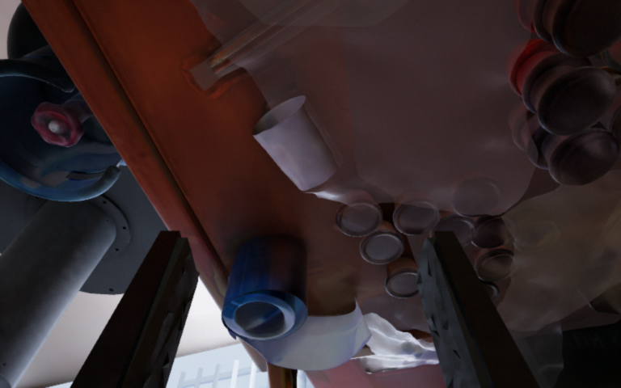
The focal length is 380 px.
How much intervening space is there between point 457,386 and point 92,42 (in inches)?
11.81

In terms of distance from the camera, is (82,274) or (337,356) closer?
(337,356)

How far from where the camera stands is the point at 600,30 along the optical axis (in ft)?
0.64

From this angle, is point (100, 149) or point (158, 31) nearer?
point (158, 31)

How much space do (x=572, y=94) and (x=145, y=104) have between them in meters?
0.29

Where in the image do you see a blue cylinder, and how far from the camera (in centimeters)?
(293,343), 41.2 centimeters

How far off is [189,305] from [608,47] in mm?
241

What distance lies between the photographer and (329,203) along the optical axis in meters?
0.35

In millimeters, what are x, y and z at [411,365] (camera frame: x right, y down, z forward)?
(141, 238, 522)

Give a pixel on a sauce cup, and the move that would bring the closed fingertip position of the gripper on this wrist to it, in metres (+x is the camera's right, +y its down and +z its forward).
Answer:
[381,248], offset (0.067, 0.035, 0.259)

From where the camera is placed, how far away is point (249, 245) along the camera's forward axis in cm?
36.6

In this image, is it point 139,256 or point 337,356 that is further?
point 139,256

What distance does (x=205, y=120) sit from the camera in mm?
301

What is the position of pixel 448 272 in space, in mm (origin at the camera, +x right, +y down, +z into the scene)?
(28, 16, 78)

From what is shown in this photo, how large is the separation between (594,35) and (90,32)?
0.31m

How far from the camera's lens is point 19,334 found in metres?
0.67

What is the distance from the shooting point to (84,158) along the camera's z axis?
0.60 meters

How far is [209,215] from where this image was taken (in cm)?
35.7

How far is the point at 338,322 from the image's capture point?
0.44 metres
